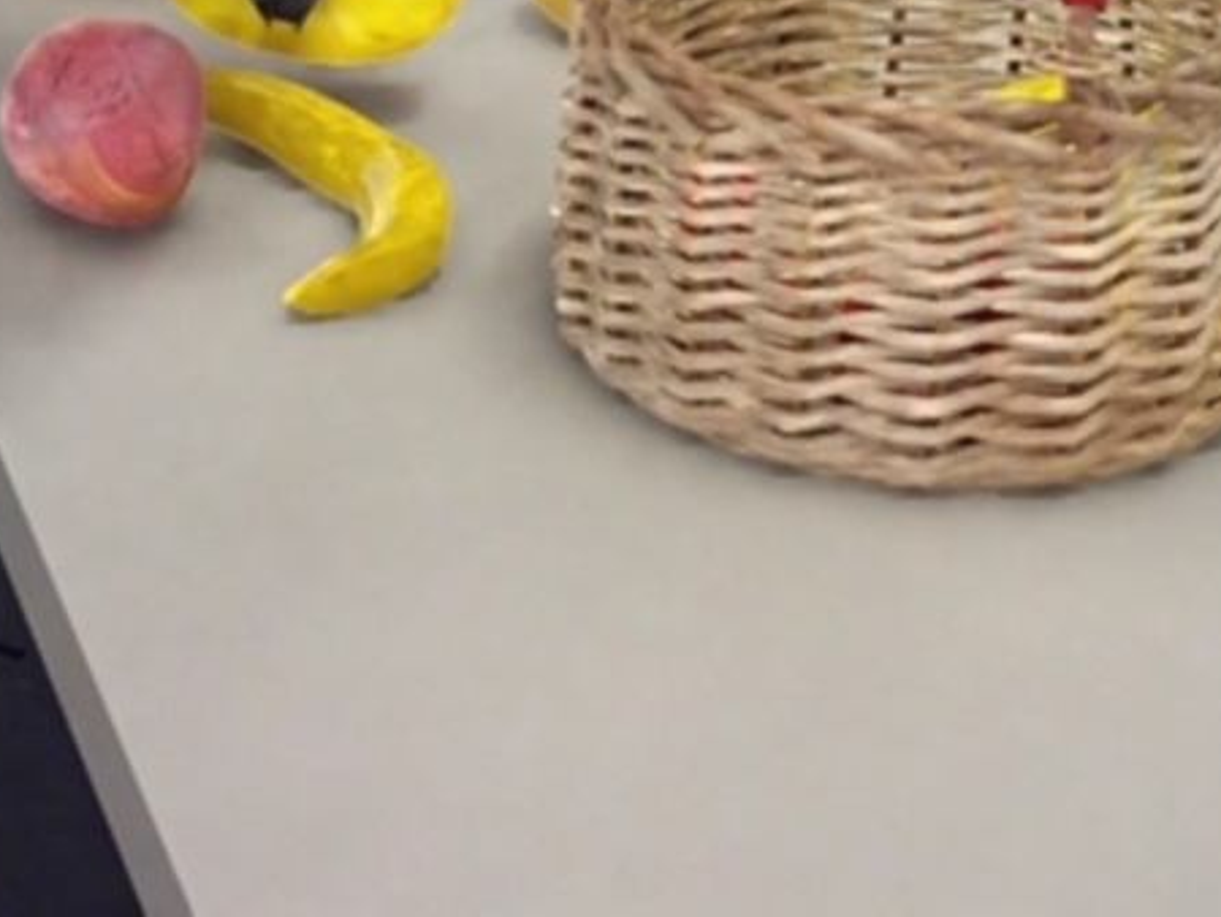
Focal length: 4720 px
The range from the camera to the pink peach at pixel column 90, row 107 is 1.33 meters.
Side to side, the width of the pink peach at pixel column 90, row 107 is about 0.06 meters.
